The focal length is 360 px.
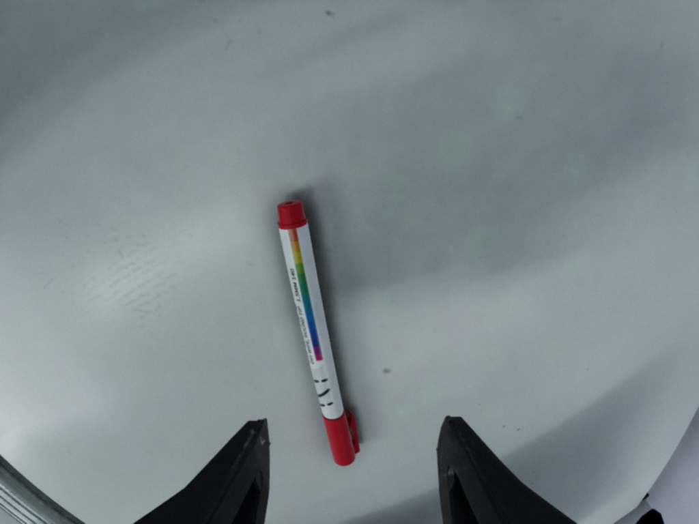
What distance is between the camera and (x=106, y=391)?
0.147m

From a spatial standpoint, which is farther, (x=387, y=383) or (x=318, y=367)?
(x=387, y=383)

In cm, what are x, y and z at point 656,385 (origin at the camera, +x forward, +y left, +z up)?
(22.7, -28.0, -11.3)

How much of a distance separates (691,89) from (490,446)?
25.9 centimetres

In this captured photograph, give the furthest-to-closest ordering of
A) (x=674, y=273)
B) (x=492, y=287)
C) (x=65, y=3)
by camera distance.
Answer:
(x=674, y=273) → (x=492, y=287) → (x=65, y=3)

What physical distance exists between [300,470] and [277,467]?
0.56 inches

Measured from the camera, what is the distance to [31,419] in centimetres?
15.1

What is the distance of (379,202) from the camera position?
0.418 ft

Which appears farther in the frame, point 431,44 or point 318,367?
point 318,367

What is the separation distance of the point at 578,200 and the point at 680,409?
0.389m

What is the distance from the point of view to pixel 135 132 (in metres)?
0.104

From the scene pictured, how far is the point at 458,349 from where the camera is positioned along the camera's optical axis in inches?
6.37

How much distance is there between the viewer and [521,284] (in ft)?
0.498

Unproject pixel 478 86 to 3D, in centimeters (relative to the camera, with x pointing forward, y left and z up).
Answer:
(11.4, -4.7, 6.4)

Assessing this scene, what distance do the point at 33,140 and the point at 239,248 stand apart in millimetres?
99

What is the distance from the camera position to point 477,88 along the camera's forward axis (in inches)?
4.48

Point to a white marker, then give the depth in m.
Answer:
(297, 225), 0.116 m

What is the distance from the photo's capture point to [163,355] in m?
0.142
